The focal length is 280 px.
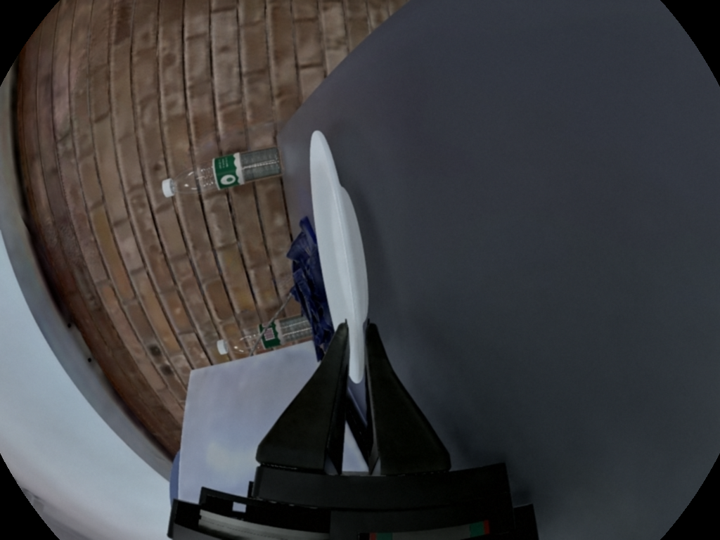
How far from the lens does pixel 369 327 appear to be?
12.2 centimetres

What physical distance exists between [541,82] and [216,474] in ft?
1.338

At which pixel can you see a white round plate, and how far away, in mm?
(329, 192), 183 mm

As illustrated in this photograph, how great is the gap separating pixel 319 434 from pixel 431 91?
103 mm

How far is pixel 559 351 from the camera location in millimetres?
50

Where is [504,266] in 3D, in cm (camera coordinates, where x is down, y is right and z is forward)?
(-0.1, 3.6, 6.3)

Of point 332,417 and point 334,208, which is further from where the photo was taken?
point 334,208

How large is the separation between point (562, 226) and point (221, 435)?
0.412 m

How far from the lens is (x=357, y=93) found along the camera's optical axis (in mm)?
115

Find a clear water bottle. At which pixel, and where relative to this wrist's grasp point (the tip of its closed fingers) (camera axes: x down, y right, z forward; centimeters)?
(211,176), offset (-19.5, -26.2, 29.7)

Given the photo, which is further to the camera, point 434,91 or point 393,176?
point 393,176

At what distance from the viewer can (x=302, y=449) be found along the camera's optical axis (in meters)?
0.062

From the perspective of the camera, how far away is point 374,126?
0.358 feet

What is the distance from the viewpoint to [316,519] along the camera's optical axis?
72mm

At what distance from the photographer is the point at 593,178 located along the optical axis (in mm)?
35

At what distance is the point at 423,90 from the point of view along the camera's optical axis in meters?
0.071

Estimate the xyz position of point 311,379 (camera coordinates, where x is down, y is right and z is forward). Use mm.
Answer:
(38, -17, 90)

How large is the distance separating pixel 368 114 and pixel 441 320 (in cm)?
9.2

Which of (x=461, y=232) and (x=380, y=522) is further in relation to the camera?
(x=461, y=232)
